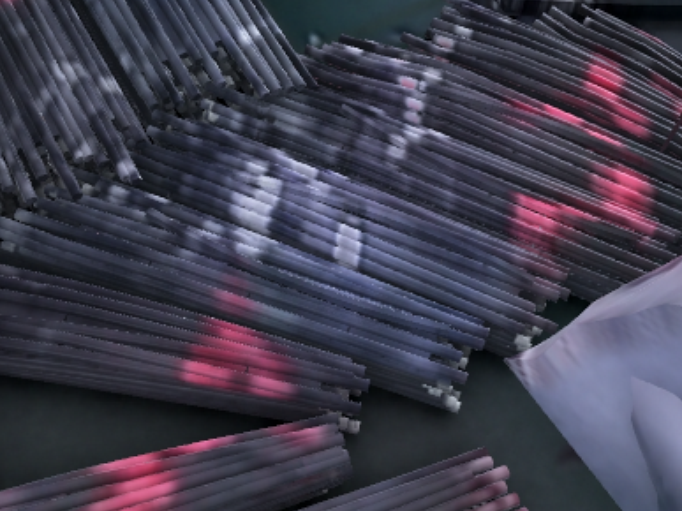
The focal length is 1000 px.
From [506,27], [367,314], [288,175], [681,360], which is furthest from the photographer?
[506,27]

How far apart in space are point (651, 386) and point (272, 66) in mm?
163

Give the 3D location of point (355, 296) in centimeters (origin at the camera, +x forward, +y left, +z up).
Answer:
(29.3, -0.4, -1.2)

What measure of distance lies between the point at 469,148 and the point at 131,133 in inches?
4.28

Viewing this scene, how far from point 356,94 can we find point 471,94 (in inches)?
1.57

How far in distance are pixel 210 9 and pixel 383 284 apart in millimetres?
116

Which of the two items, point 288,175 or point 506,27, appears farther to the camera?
point 506,27

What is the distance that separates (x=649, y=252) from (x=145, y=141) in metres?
0.163

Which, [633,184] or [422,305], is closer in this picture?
[422,305]

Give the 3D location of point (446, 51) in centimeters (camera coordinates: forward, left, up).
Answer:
(36.0, -3.8, 7.4)

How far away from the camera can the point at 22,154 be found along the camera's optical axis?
12.22 inches

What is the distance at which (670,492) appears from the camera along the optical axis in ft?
0.788

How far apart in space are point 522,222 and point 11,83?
0.167 m

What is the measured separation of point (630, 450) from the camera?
0.256 m

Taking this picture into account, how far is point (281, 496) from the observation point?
0.269m

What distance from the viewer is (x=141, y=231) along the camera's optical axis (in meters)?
0.300

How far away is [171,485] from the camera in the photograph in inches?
10.33

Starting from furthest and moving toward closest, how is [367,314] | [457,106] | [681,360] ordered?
[457,106] > [367,314] > [681,360]

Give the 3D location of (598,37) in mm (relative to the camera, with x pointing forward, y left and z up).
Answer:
(376, -98, 83)

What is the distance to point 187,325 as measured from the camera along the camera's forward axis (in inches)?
11.25

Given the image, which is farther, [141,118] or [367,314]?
[141,118]

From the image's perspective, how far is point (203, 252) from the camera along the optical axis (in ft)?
0.977

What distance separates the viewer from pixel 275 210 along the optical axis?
1.008 ft
